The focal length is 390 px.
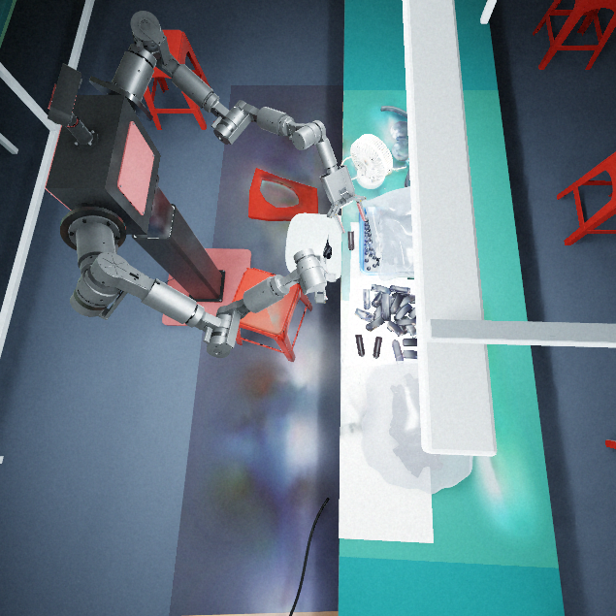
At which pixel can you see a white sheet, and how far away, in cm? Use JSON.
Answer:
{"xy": [354, 328], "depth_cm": 140.9}

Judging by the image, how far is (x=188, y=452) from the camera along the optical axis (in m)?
2.014

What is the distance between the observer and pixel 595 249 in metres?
2.249

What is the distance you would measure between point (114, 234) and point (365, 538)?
3.912 feet

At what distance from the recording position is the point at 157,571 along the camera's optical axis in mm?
1866

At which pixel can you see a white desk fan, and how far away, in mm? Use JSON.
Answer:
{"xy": [372, 177], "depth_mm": 1477}

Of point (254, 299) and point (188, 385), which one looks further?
point (188, 385)

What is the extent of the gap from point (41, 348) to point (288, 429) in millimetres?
1469

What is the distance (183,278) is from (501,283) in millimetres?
1401

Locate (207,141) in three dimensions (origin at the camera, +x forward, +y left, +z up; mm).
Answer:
(2567, 663, 1096)

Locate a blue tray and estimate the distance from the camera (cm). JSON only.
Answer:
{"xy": [361, 257], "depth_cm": 146.1}

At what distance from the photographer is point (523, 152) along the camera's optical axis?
245.2 centimetres

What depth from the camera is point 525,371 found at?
1.346 meters

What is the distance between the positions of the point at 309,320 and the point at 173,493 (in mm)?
1123

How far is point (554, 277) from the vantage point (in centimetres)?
221.0

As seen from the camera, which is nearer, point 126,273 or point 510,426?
point 126,273

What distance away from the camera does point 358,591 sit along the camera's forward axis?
1180mm

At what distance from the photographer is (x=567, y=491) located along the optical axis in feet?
6.227

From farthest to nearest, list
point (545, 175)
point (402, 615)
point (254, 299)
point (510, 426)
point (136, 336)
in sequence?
point (545, 175) → point (136, 336) → point (510, 426) → point (402, 615) → point (254, 299)

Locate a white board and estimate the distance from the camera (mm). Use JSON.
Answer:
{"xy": [368, 506], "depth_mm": 1243}

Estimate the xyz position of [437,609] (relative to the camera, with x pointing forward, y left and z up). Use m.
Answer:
(1.159, -0.385, -0.894)
